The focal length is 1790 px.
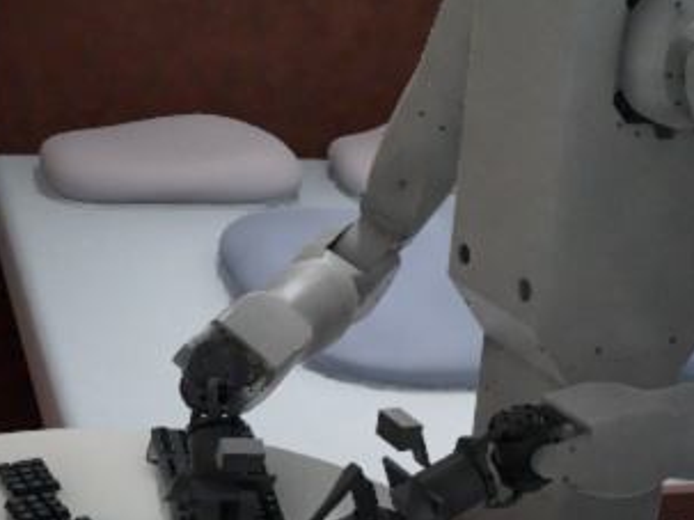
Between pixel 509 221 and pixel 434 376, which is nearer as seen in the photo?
pixel 509 221

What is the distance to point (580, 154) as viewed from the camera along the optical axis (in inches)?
71.81

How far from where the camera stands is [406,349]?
10.629ft

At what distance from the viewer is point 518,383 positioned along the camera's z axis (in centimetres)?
201.6

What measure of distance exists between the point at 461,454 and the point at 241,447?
8.89 inches

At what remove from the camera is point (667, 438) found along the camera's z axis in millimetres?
1741

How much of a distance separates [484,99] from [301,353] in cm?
34.1

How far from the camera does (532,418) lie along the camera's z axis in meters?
1.68

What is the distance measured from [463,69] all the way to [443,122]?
0.252 feet

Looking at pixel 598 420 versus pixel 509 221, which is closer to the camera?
pixel 598 420

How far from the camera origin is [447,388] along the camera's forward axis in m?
3.24

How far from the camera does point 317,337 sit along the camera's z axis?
2.05 metres

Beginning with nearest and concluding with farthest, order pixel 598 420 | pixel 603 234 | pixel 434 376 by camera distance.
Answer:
pixel 598 420 → pixel 603 234 → pixel 434 376

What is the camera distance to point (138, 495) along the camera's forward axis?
2.06 metres

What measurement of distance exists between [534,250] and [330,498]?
1.203 ft

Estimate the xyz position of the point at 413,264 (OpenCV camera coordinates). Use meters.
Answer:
(0.131, 0.009, 3.527)

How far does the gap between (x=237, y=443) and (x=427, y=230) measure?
1.97m

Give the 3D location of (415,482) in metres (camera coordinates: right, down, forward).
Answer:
(0.063, 0.205, 1.645)

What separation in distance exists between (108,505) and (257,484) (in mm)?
276

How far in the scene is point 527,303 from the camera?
188.2 cm

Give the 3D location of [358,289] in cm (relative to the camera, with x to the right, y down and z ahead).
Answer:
(1.4, 3.6, 217.5)

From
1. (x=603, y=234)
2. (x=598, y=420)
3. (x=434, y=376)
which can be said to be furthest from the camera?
(x=434, y=376)
